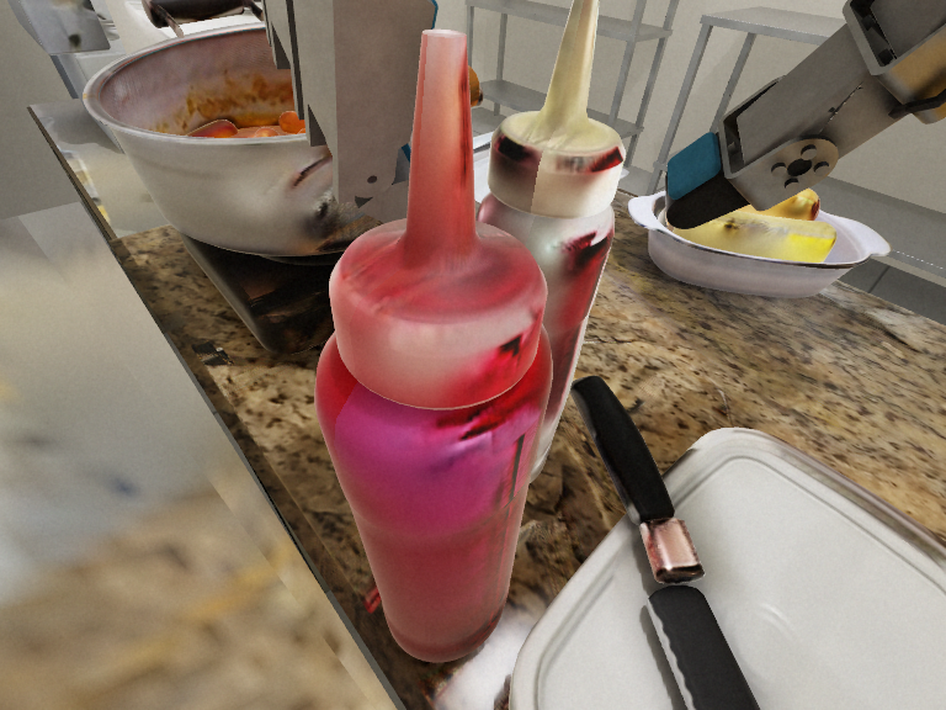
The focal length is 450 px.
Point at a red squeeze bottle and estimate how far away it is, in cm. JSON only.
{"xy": [405, 496], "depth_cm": 10.2}
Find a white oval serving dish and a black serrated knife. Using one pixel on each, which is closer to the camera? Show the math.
White oval serving dish: pixel (853, 236), depth ≈ 43.8 cm
Black serrated knife: pixel (680, 560), depth ≈ 18.9 cm
Compare the depths: 18.9 < 43.8
Answer: black serrated knife
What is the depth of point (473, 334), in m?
0.081
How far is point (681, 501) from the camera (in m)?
0.227
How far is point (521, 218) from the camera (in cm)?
15.6
